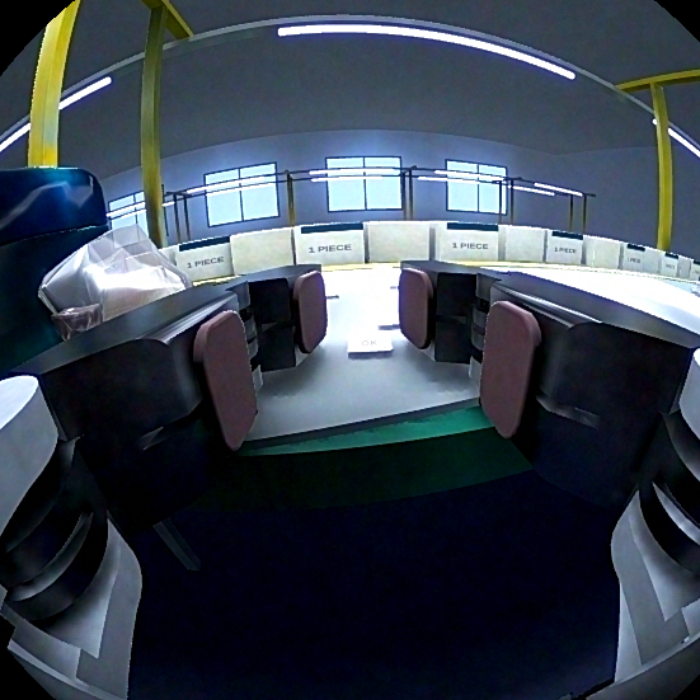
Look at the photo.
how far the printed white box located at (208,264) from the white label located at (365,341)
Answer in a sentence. The printed white box located at (208,264) and the white label located at (365,341) sit about 40.0 centimetres from each other.
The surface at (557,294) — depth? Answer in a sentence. The camera is separated from the surface at (557,294) by 6.1 centimetres.
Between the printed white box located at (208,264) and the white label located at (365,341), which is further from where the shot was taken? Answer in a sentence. Between the white label located at (365,341) and the printed white box located at (208,264), the one lying at greater depth is the printed white box.
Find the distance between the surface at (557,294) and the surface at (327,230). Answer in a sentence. The surface at (557,294) and the surface at (327,230) are 41.3 centimetres apart.
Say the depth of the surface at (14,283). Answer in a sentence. The camera's distance to the surface at (14,283) comes out to 14.4 centimetres.
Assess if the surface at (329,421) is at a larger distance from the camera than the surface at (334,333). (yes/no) no
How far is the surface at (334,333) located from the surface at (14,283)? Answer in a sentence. The surface at (14,283) lies at a distance from the surface at (334,333) of about 25.9 centimetres.
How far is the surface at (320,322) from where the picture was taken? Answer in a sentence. The z-distance from the camera to the surface at (320,322) is 13.2 centimetres.
